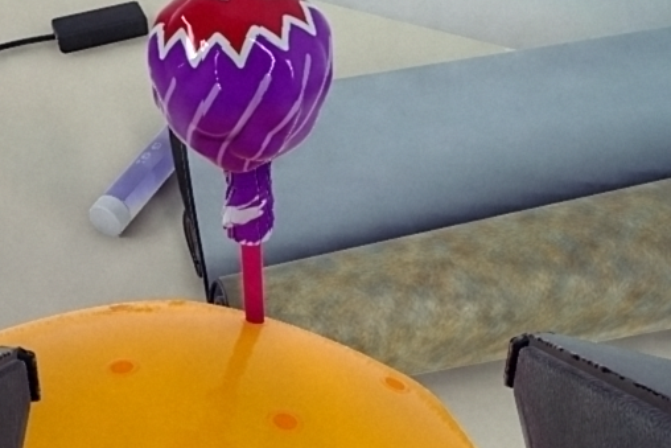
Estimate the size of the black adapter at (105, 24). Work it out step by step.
True span ≈ 6.5 cm
Endpoints: (55, 36), (146, 16)
Apparent span = √((146 - 55)² + (36 - 16)²) = 93 px
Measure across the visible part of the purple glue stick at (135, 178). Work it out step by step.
True span ≈ 2.1 cm
Endpoints: (125, 169), (153, 194)
Apparent span = √((153 - 125)² + (194 - 169)²) = 38 px
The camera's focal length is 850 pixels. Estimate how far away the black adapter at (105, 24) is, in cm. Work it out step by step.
Depth = focal length · true span / apparent span = 850 · 6.5 / 93 = 59.4 cm
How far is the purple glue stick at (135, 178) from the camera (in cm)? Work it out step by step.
Depth = focal length · true span / apparent span = 850 · 2.1 / 38 = 47.0 cm
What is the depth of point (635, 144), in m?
0.43
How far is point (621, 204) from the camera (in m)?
0.40
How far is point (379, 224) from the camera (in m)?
0.44
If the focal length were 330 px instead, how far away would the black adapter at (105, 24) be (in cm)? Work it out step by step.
Depth = focal length · true span / apparent span = 330 · 6.5 / 93 = 23.1 cm
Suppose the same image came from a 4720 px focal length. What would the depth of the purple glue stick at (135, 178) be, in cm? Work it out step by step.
Depth = focal length · true span / apparent span = 4720 · 2.1 / 38 = 260.8 cm
